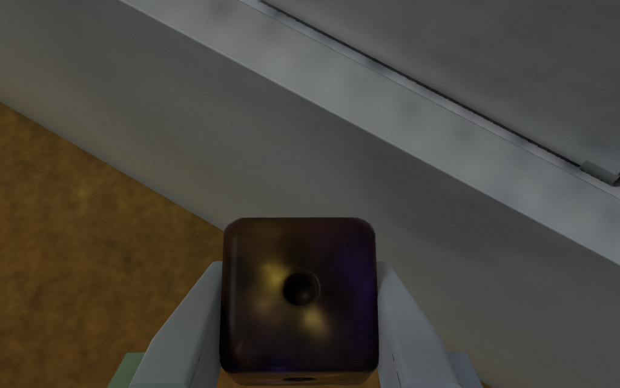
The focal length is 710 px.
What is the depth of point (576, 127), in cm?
18.8
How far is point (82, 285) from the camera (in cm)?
43.0
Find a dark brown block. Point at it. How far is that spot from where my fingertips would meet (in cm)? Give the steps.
Where the fingertips would meet: pixel (300, 293), depth ~ 19.2 cm
Dark brown block: pixel (310, 273), depth ~ 16.7 cm
Forward = object depth - fingertip depth = 16.7 - 19.2 = -2.5 cm
Right of the fingertips ~ 0.3 cm
Down from the fingertips ~ -0.8 cm
Distance = sqrt(forward**2 + right**2 + down**2) = sqrt((-2.5)**2 + 0.3**2 + (-0.8)**2) = 2.6 cm
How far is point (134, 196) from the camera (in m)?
0.45
